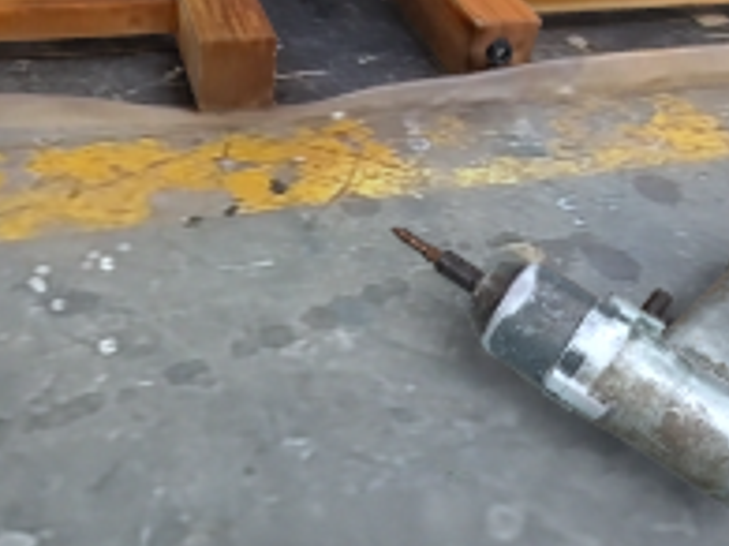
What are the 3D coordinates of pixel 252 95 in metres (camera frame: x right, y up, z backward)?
(-0.067, 0.099, -0.458)

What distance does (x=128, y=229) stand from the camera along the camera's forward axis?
1.258ft

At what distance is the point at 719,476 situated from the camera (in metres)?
0.295

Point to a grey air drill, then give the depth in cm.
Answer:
[637,379], 30.4 cm

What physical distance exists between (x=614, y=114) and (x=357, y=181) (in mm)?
188

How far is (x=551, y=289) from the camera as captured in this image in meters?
0.321

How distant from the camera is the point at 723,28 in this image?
62.2 centimetres

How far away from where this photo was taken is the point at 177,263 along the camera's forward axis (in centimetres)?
37.1

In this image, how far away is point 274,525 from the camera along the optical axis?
28.2 centimetres

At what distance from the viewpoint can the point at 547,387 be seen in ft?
1.038

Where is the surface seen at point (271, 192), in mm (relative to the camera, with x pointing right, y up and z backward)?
(-52, 40, -419)

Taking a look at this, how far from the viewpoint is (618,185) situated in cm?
46.5

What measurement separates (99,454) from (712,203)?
0.356 metres
